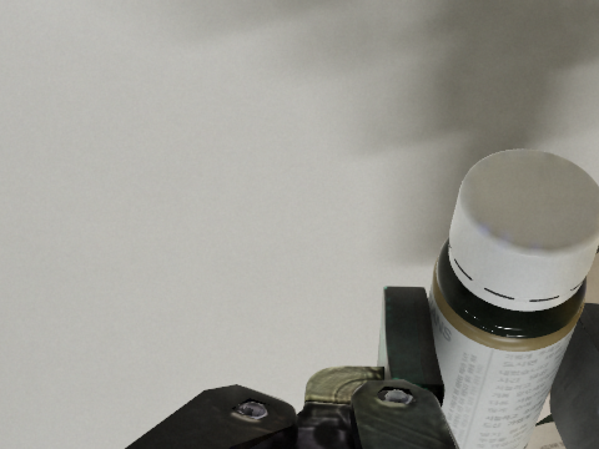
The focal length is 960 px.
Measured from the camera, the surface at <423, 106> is 0.185 metres away.
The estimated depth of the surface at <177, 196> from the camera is 0.198 metres.
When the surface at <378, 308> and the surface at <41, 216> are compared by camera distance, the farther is the surface at <378, 308>.
